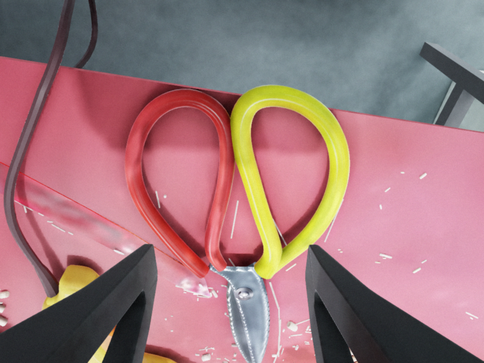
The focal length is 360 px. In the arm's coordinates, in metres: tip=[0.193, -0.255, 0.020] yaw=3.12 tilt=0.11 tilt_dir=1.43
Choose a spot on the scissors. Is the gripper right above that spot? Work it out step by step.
Scissors: pixel (233, 144)
Spot straight below the gripper: (236, 163)
Error right in the image ≈ -0.001 m
Error up in the image ≈ 0.011 m
Image right, in the arm's axes = (cos(yaw), sin(yaw)) = (cos(3.12), sin(3.12)) = (-1.000, 0.022)
Image up, in the arm's axes = (-sin(yaw), cos(yaw)) = (-0.022, -1.000)
Move = error right * image right + error up * image up = -0.001 * (-1.000, 0.022) + 0.011 * (-0.022, -1.000) = (0.001, -0.011) m
Goal = tip + move = (0.193, -0.255) + (0.001, -0.011) = (0.194, -0.266) m
Length of the move = sqrt(0.001^2 + (-0.011)^2) = 0.011 m
Lined up (within 0.02 m)? 0.011 < 0.02, so yes
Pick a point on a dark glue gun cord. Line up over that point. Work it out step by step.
Dark glue gun cord: pixel (53, 66)
Spot straight below the gripper: (236, 163)
Error right in the image ≈ -0.072 m
Error up in the image ≈ 0.044 m
Image right, in the arm's axes = (cos(yaw), sin(yaw)) = (cos(3.12), sin(3.12)) = (-1.000, 0.022)
Image up, in the arm's axes = (-sin(yaw), cos(yaw)) = (-0.022, -1.000)
Move = error right * image right + error up * image up = -0.072 * (-1.000, 0.022) + 0.044 * (-0.022, -1.000) = (0.071, -0.046) m
Goal = tip + move = (0.193, -0.255) + (0.071, -0.046) = (0.264, -0.301) m
Length of the move = sqrt(0.071^2 + (-0.046)^2) = 0.085 m
Lined up to begin with (within 0.02 m)? 0.085 >= 0.02, so no
